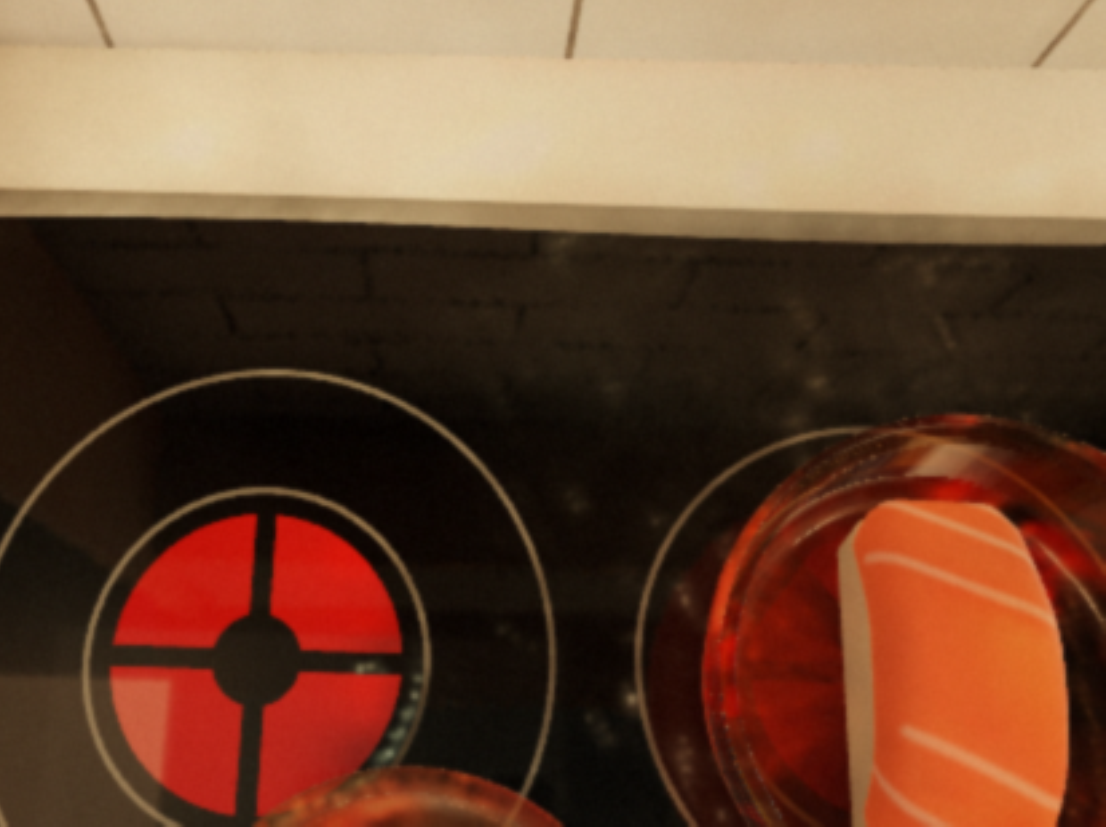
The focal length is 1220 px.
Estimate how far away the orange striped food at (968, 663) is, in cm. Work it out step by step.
Real size ≈ 3.5 cm
Endpoints: (844, 670), (1062, 658)
Size in pixels = √((1062 − 844)² + (670 − 658)²) = 218 px
Distance from the camera = focal length × real size ÷ size in pixels = 1220 × 3.5 ÷ 218 = 19.6 cm
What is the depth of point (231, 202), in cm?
24.9
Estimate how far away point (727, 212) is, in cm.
24.8
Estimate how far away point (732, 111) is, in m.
0.26
